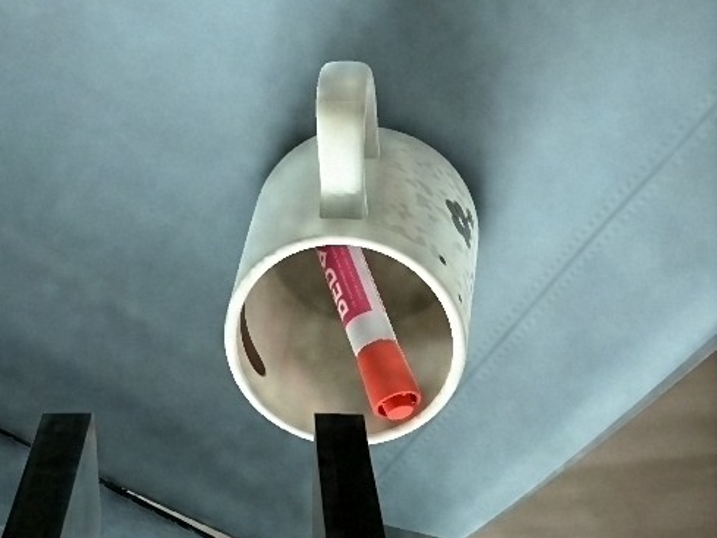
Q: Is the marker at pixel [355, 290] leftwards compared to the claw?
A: No.
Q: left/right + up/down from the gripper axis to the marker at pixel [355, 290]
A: 48 millimeters to the right, 86 millimeters down.
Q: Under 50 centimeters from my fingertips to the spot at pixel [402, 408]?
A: Yes.
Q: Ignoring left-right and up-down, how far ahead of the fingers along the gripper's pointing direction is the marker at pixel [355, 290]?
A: Roughly 238 millimeters.
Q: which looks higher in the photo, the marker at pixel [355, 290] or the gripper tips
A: The marker at pixel [355, 290].
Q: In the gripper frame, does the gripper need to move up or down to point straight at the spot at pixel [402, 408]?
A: Down.
